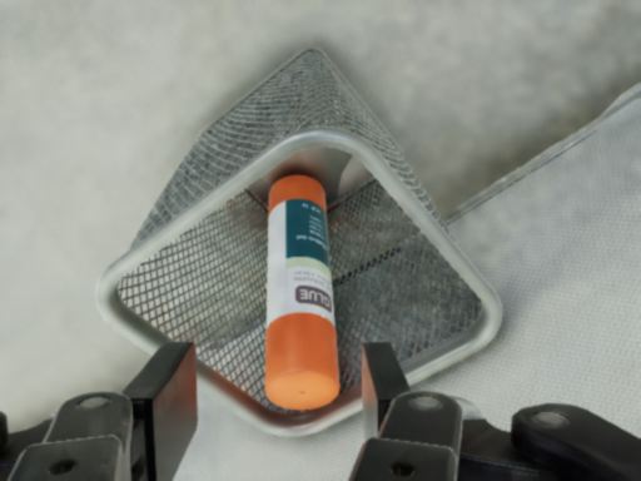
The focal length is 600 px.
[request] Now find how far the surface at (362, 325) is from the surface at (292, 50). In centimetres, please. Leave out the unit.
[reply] 11.5
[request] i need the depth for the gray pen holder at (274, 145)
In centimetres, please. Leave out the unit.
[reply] 15.2
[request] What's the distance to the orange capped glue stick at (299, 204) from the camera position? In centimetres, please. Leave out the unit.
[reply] 26.1
